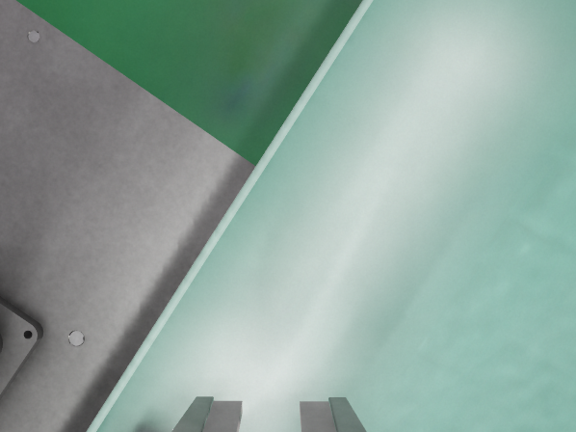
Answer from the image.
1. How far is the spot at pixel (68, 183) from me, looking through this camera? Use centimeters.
47.7
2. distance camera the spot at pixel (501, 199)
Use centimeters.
19.3
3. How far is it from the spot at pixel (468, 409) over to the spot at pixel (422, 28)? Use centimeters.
11.9
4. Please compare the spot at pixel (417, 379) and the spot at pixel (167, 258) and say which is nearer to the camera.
spot at pixel (417, 379)
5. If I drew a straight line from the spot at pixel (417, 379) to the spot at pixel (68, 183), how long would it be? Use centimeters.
36.0
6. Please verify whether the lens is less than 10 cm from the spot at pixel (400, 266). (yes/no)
No
